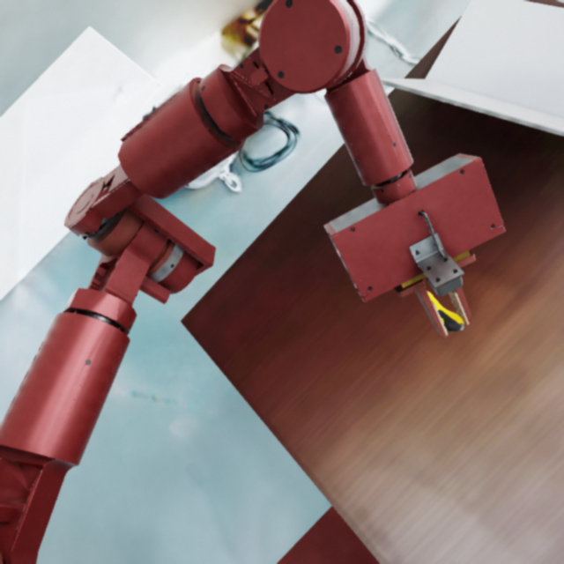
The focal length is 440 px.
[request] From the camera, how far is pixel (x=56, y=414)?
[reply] 36.9 cm
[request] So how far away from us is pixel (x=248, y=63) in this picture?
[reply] 33.5 cm
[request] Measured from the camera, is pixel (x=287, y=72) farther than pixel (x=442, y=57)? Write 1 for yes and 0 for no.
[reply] 0
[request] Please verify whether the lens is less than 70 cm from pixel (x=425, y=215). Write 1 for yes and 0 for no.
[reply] 1
